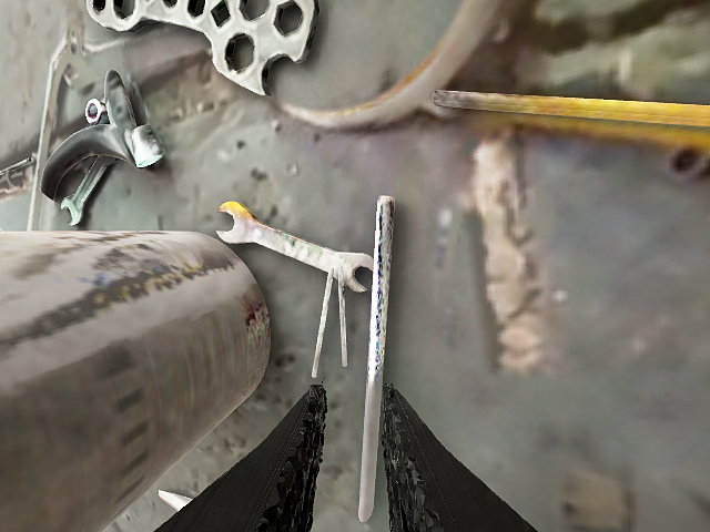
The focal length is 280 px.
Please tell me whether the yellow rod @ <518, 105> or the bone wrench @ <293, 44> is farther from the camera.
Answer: The bone wrench.
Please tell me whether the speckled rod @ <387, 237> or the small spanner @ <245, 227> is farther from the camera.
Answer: The small spanner.
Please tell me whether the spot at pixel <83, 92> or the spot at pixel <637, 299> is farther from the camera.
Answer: The spot at pixel <83, 92>.
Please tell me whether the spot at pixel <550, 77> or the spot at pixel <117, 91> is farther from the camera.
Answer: The spot at pixel <117, 91>.
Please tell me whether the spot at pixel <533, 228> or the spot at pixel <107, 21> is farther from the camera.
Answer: The spot at pixel <107, 21>.
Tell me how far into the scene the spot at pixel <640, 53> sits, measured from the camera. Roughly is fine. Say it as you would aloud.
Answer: Nine centimetres.
